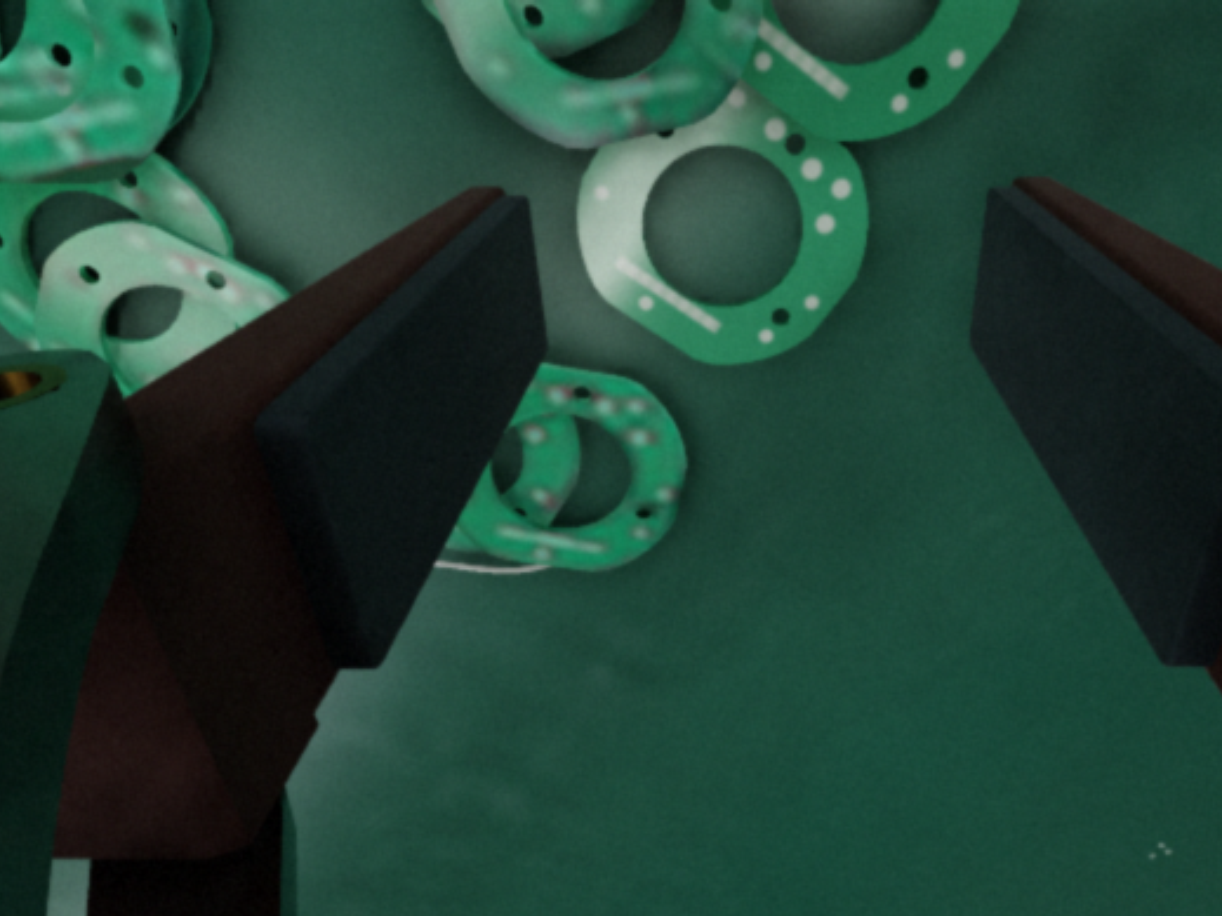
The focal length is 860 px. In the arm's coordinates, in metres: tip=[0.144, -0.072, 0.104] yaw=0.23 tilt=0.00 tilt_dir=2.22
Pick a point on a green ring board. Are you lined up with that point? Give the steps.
Green ring board: pixel (67, 293)
Going straight down, the gripper lands at: (754, 210)
Offset right in the image: about -0.108 m
Offset up in the image: about -0.009 m
Image right, in the arm's axes = (cos(yaw), sin(yaw)) = (cos(0.23), sin(0.23)) = (0.974, 0.228)
Image up, in the arm's axes = (-sin(yaw), cos(yaw)) = (-0.228, 0.974)
Move = offset right * image right + offset up * image up = -0.108 * (0.974, 0.228) + (-0.009) * (-0.228, 0.974) = (-0.103, -0.033) m
New position = tip + move = (0.144, -0.072) + (-0.103, -0.033) = (0.041, -0.105) m
Length of the move = sqrt((-0.103)^2 + (-0.033)^2) = 0.108 m
Lined up (within 0.02 m)? 0.108 >= 0.02, so no
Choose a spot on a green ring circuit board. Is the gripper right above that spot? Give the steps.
Green ring circuit board: pixel (620, 220)
Going straight down, the gripper lands at: (754, 210)
Offset right in the image: about -0.021 m
Offset up in the image: about 0.000 m
Image right, in the arm's axes = (cos(yaw), sin(yaw)) = (cos(0.23), sin(0.23)) = (0.974, 0.228)
Image up, in the arm's axes = (-sin(yaw), cos(yaw)) = (-0.228, 0.974)
Move = offset right * image right + offset up * image up = -0.021 * (0.974, 0.228) + 0.000 * (-0.228, 0.974) = (-0.020, -0.005) m
New position = tip + move = (0.144, -0.072) + (-0.020, -0.005) = (0.124, -0.077) m
Length of the move = sqrt((-0.020)^2 + (-0.005)^2) = 0.021 m
Lined up (within 0.02 m)? 0.021 >= 0.02, so no
